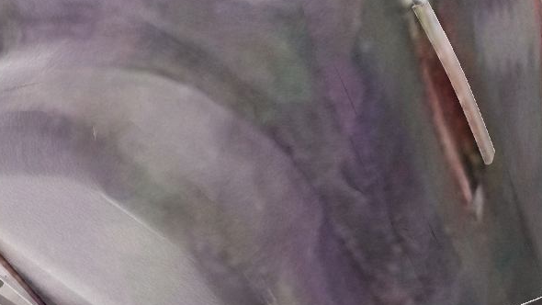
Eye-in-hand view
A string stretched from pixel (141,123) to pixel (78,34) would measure 49mm.
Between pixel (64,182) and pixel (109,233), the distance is 25mm.
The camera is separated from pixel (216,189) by 234mm.
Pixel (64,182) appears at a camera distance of 255mm.
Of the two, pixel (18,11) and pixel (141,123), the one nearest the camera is pixel (141,123).
